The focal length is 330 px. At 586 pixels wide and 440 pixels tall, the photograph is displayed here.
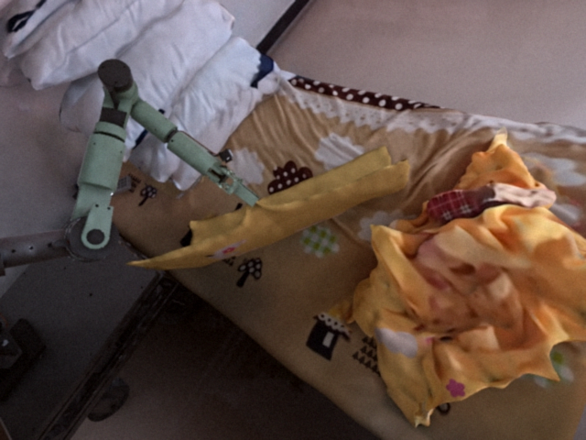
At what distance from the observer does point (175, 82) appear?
1055mm

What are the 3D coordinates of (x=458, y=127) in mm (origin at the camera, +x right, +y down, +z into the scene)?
(501, -279, 1006)

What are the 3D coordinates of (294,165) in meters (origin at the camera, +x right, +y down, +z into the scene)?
(0.005, -0.193, 1.176)

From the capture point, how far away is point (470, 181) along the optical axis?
2.782ft

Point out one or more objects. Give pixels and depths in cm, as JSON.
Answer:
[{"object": "crumpled yellow cloth", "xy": [416, 290], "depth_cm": 74.9}, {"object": "crumpled orange cloth", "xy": [499, 154], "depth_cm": 80.6}]

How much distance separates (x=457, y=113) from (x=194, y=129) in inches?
33.95

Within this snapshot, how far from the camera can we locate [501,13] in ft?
5.157

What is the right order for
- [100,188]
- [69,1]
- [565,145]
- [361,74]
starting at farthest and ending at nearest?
[361,74] > [69,1] > [565,145] > [100,188]

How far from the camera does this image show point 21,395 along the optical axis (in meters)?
0.974

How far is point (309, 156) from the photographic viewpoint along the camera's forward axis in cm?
116.1

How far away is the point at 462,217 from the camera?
0.720m

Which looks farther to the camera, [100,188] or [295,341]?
[295,341]

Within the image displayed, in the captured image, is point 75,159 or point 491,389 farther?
point 75,159

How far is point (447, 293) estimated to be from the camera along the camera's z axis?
0.754 metres

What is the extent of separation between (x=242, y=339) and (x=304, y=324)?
0.438 m

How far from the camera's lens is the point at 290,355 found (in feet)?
2.868

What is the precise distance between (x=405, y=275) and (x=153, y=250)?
871mm

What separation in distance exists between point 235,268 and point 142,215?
488 millimetres
